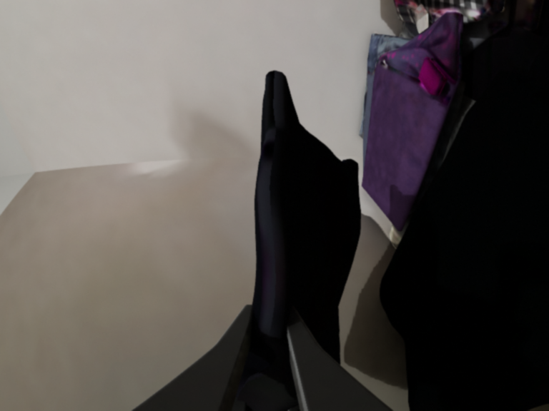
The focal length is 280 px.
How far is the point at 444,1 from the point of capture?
0.23m

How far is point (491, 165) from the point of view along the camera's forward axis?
181mm

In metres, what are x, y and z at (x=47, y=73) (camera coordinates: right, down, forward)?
(-0.599, -0.350, 0.517)

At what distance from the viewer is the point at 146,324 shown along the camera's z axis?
0.38 metres

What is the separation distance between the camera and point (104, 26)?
451 mm

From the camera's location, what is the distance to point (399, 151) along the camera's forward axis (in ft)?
1.21

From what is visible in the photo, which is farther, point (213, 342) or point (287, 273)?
point (213, 342)

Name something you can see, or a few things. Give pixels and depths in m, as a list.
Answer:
- purple garment (418, 70): 0.294 m

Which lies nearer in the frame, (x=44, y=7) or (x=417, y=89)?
(x=417, y=89)

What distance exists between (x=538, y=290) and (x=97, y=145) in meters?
0.91

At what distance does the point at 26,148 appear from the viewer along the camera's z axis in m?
0.69

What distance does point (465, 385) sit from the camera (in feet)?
0.53

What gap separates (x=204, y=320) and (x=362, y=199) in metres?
0.37

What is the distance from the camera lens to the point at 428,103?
292 mm

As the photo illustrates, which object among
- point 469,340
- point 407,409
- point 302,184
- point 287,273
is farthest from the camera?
point 407,409

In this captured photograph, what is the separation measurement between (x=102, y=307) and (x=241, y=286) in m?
0.25

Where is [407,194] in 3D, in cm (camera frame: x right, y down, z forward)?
(19.1, -1.6, 37.5)

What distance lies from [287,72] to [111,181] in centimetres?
51.6
